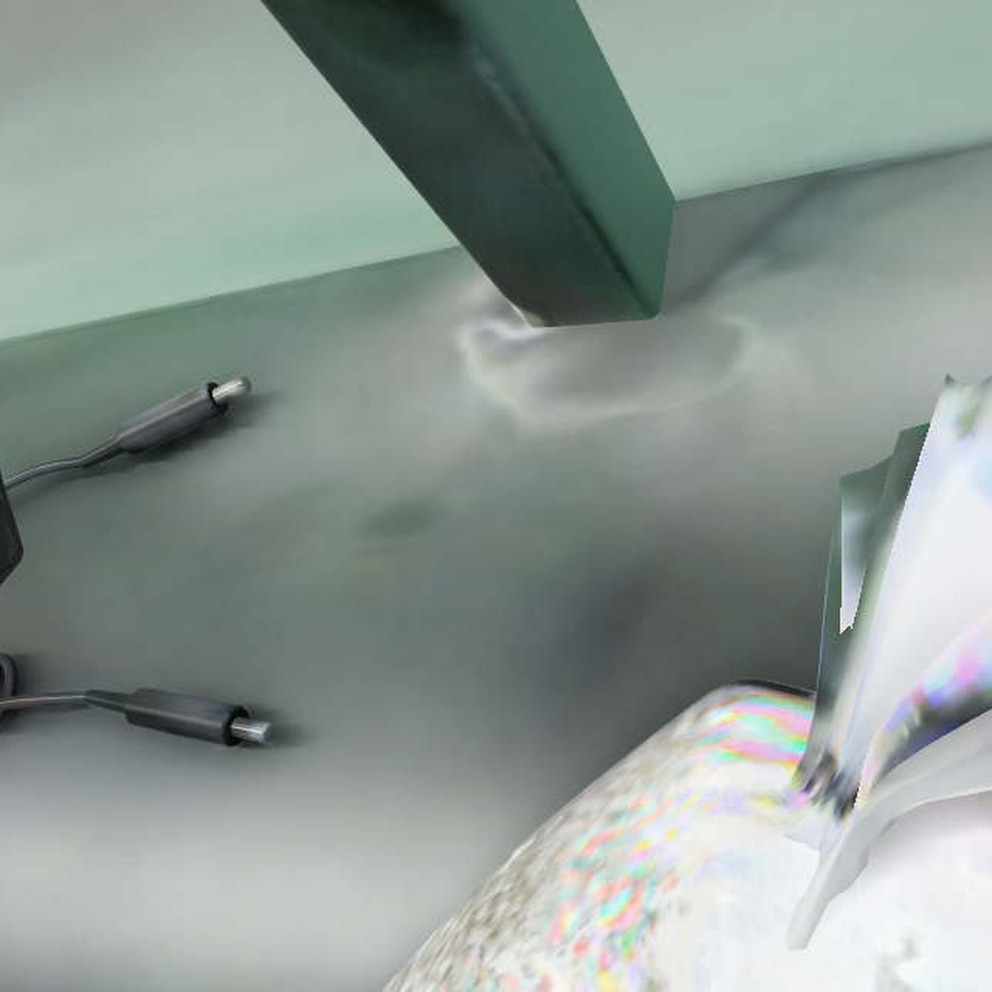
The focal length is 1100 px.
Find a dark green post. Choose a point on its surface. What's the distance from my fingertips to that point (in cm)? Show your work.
Where the fingertips would meet: at (506, 400), depth ≈ 9.2 cm
Dark green post: at (586, 189), depth ≈ 25.1 cm
Ahead = object depth - fingertip depth = 25.1 - 9.2 = 15.9 cm
Right of the fingertips ≈ 1.1 cm
Down from the fingertips ≈ -6.2 cm
Total distance = √(ahead² + right² + down²) = √(15.9² + 1.1² + (-6.2)²) = 17.1 cm
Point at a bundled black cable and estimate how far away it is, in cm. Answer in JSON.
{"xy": [143, 706], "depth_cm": 29.9}
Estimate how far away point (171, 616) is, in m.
0.33
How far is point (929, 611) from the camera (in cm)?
16.6
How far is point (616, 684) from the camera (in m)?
0.26
